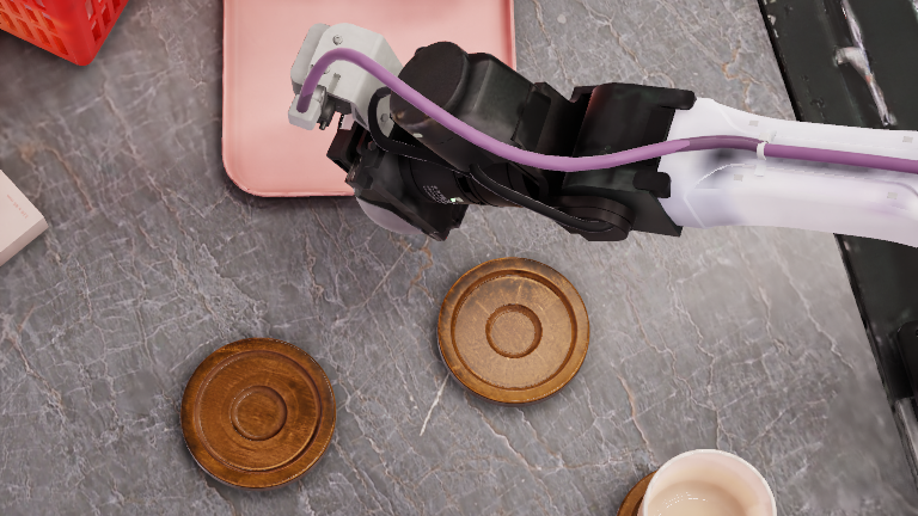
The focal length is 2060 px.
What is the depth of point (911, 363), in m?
1.474
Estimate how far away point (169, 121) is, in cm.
154.6
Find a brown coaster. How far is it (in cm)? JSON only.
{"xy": [519, 345], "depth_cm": 149.0}
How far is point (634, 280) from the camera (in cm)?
151.4
